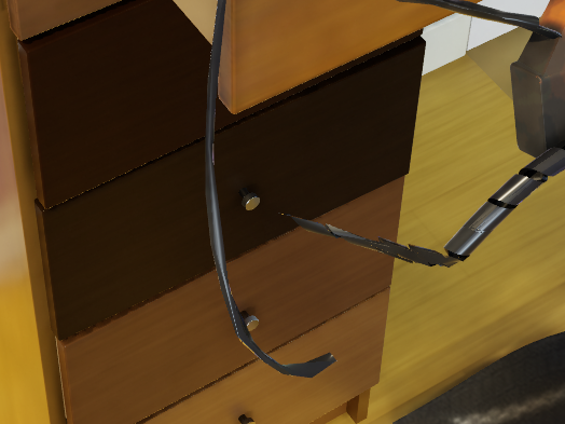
In camera coordinates, the surface at 110,146 has a depth of 1.3 meters.
From the camera's viewpoint, the farther of the surface at 535,220 and the surface at 248,245 is the surface at 535,220.
Ranking the surface at 499,52 and the surface at 253,329 by depth, the farther comes out as the surface at 499,52.
The 3D distance between the surface at 259,262 and the surface at 535,220 comes to 0.7 meters.
From the viewpoint of this photo, the surface at 259,262 is 1.5 meters away.
